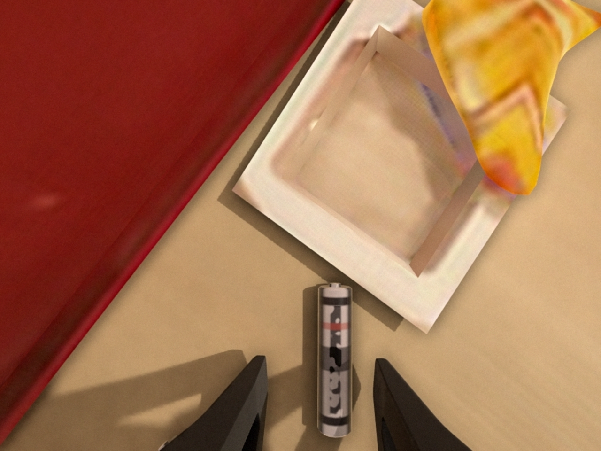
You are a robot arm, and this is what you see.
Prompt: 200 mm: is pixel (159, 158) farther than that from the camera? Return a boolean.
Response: False

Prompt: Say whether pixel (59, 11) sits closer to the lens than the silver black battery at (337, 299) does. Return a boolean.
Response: True

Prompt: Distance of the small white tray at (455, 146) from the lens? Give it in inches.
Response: Around 4.6 in.

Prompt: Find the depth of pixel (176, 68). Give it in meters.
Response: Maybe 0.088 m.

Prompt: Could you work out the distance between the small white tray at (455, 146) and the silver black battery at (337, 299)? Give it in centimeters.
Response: It's about 6.1 cm.

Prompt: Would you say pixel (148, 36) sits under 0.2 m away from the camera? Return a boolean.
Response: True

